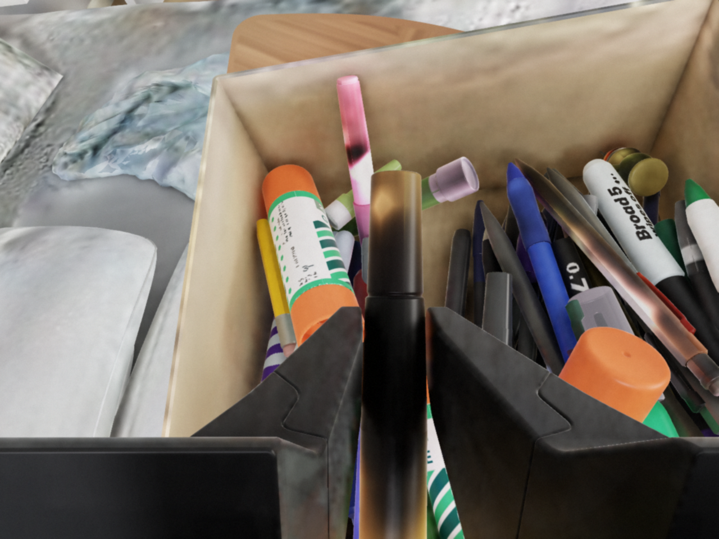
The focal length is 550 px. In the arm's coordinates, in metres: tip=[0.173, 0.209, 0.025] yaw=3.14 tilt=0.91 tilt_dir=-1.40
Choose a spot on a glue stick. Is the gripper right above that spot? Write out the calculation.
Glue stick: at (295, 198)
Where the gripper would land: (429, 424)
Offset right in the image ≈ -0.052 m
Offset up in the image ≈ 0.099 m
Image right, in the arm's axes = (cos(yaw), sin(yaw)) = (cos(3.14), sin(3.14)) = (-1.000, 0.002)
Image up, in the arm's axes = (-sin(yaw), cos(yaw)) = (-0.002, -1.000)
Move = offset right · image right + offset up · image up = -0.052 · (-1.000, 0.002) + 0.099 · (-0.002, -1.000) = (0.052, -0.099) m
Target = tip + move = (0.173, 0.209) + (0.052, -0.099) = (0.225, 0.110) m
Length of the move = √(0.052² + (-0.099)²) = 0.112 m
Lined up (within 0.02 m)? 0.112 ≥ 0.02, so no
